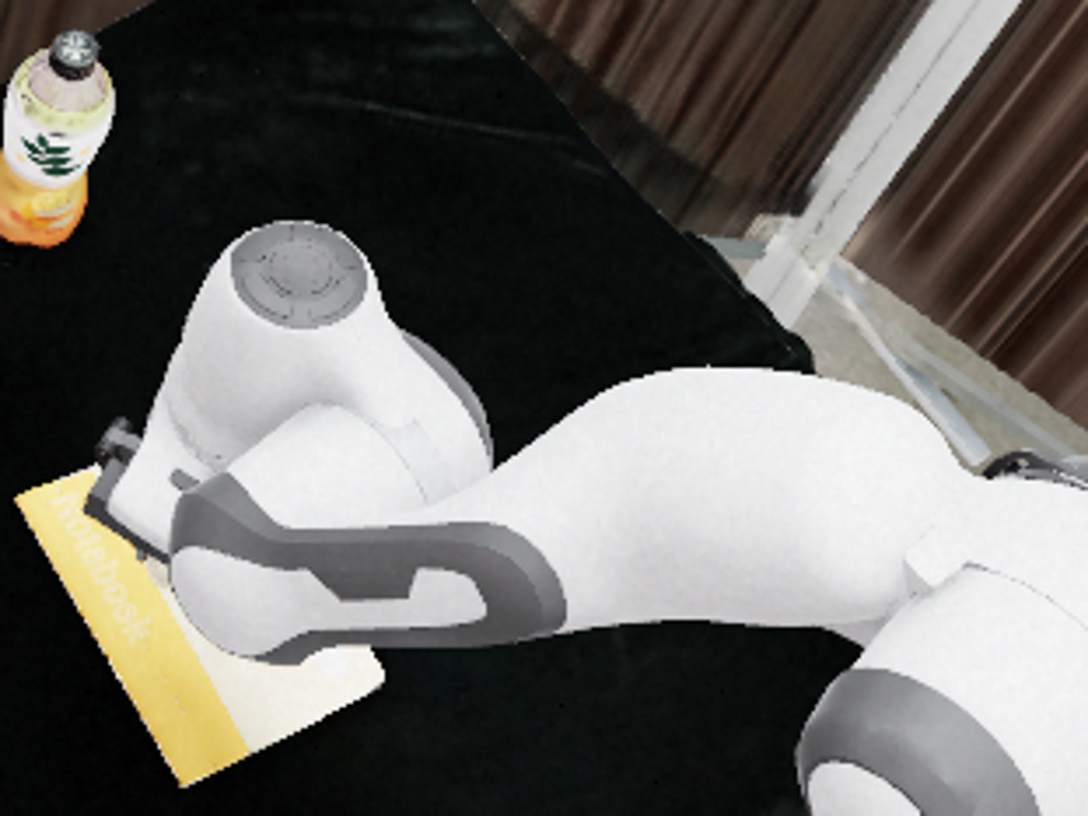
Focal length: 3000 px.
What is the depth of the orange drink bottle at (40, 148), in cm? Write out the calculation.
Real size: about 5.8 cm
Opposite edges: (3, 138), (90, 162)
Size in the image = sqrt((90 - 3)^2 + (162 - 138)^2) = 90 px
Distance = focal length * real size / size in the image = 3000 * 5.8 / 90 = 193.3 cm
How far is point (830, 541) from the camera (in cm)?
121.4
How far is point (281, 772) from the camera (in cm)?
184.4
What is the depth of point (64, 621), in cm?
187.4
